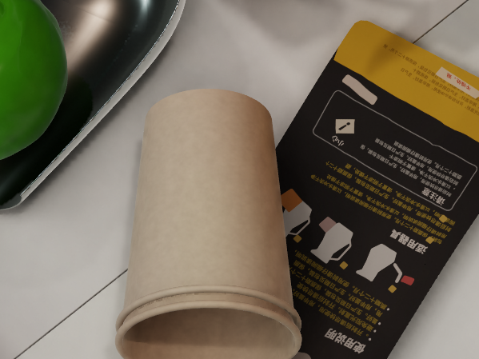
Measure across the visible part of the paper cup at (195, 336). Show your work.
Physical size ≈ 7.0 cm
Endpoints: (115, 336), (301, 336)
Apparent size = 301 − 115 = 186 px
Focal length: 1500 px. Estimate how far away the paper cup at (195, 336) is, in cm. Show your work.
Depth = focal length × physical size ÷ apparent size = 1500 × 7.0 ÷ 186 = 56.5 cm
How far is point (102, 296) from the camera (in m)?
0.634
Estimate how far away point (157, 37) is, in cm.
66.0
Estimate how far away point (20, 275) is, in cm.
63.9
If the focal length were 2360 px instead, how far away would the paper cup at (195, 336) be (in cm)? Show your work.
Depth = focal length × physical size ÷ apparent size = 2360 × 7.0 ÷ 186 = 88.8 cm
